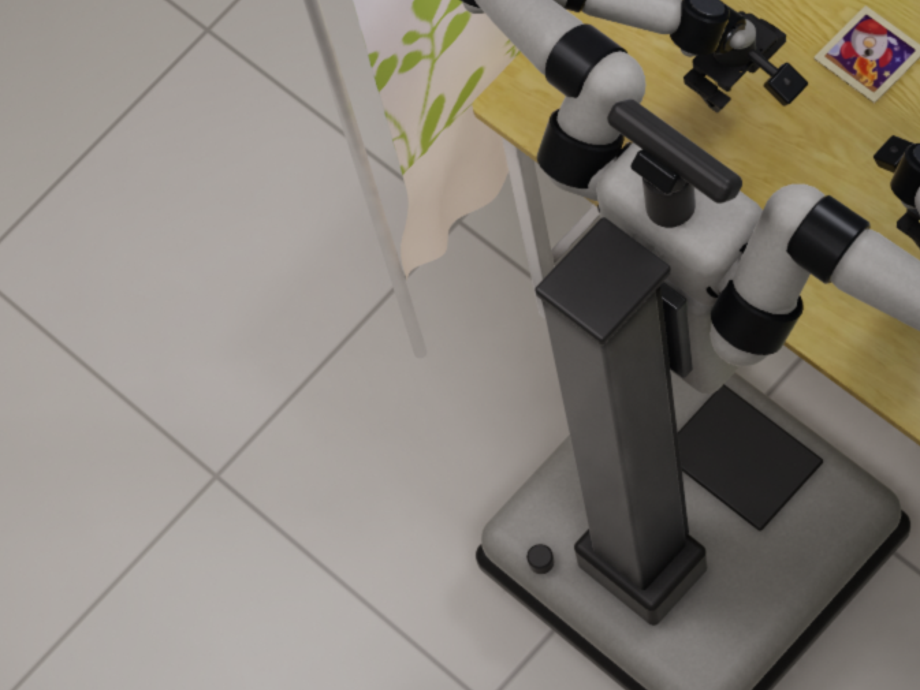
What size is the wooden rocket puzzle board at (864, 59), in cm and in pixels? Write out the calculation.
Actual size ≈ 11.1 cm
Edge pixels: (843, 81), (896, 28)
Size in pixels = √((896 - 843)² + (81 - 28)²) = 75 px
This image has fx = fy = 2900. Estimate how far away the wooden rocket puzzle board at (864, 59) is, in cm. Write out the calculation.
Distance = focal length · actual size / size in pixels = 2900 · 11.1 / 75 = 429.2 cm
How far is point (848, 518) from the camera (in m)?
4.363
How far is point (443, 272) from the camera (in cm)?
486.2
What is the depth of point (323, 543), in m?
4.708
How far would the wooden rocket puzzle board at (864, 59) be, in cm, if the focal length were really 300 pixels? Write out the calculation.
Distance = focal length · actual size / size in pixels = 300 · 11.1 / 75 = 44.4 cm
